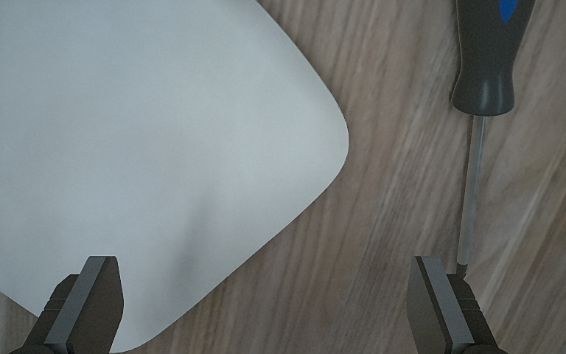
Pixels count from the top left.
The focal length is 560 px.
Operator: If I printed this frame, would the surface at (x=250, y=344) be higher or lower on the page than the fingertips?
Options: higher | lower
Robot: lower
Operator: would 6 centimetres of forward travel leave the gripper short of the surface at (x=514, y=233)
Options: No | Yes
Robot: Yes
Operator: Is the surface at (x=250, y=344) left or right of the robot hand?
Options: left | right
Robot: left
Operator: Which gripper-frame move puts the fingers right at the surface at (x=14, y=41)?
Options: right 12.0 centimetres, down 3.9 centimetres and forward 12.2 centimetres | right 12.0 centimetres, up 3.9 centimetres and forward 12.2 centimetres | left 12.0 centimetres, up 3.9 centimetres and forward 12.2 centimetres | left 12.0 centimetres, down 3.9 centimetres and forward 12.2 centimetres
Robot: left 12.0 centimetres, up 3.9 centimetres and forward 12.2 centimetres
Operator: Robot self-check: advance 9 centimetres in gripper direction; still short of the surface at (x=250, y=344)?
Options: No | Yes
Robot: Yes
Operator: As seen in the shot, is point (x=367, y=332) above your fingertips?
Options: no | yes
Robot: no
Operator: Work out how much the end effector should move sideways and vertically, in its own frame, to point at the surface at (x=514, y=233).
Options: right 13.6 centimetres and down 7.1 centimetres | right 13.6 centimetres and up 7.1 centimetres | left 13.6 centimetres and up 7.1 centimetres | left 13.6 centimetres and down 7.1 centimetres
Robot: right 13.6 centimetres and down 7.1 centimetres
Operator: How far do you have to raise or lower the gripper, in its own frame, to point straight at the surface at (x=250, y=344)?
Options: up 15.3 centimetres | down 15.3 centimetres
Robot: down 15.3 centimetres
